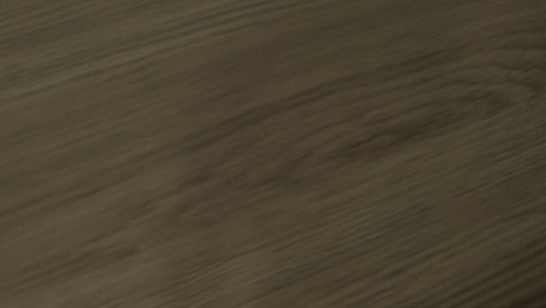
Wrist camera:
### How far is the spot at pixel 207,295 from where the picture was taken, in centimeters? Roughly is fine.
21 cm.

### How far is the spot at pixel 484,43 from where the picture was taken, in centimeters? Roughly is fine.
25 cm.

### How far is the spot at pixel 99,123 from where the picture was taken, in centimeters? Roughly is fine.
24 cm.

